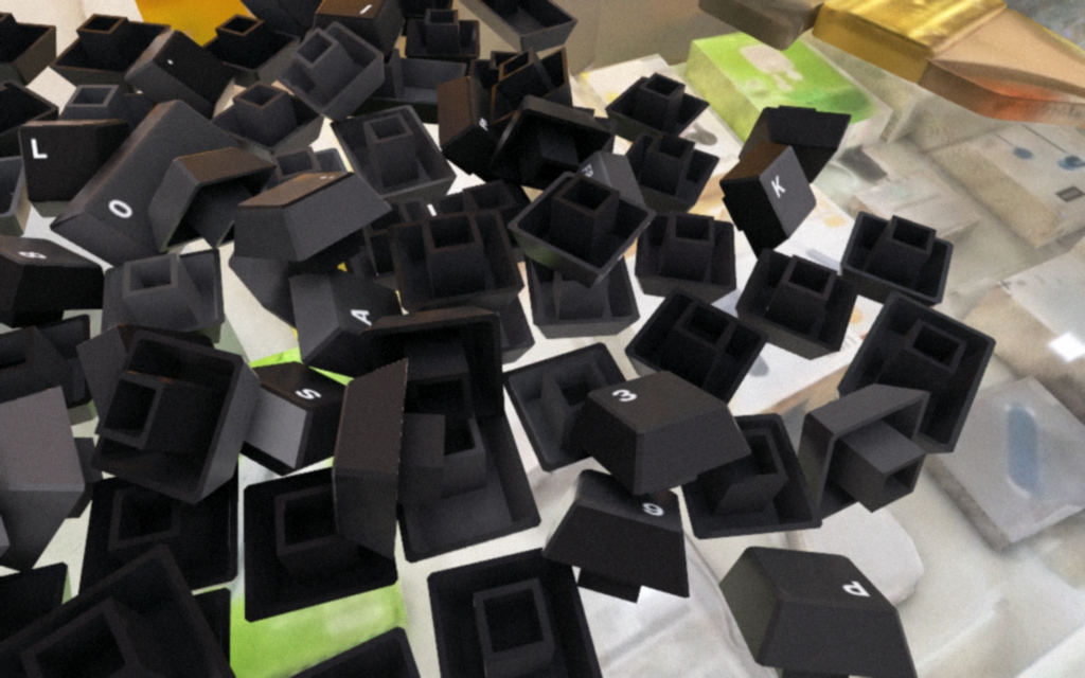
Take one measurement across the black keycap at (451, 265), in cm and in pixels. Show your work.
Actual size ≈ 1.8 cm
Edges: (395, 276), (513, 254)
Size in pixels = √((513 − 395)² + (276 − 254)²) = 120 px
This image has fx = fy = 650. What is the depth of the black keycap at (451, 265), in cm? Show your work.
Distance = focal length × actual size ÷ size in pixels = 650 × 1.8 ÷ 120 = 9.8 cm
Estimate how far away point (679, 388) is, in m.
0.087
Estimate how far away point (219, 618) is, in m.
0.079
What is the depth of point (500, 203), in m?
0.122
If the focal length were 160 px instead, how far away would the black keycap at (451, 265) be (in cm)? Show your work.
Distance = focal length × actual size ÷ size in pixels = 160 × 1.8 ÷ 120 = 2.4 cm
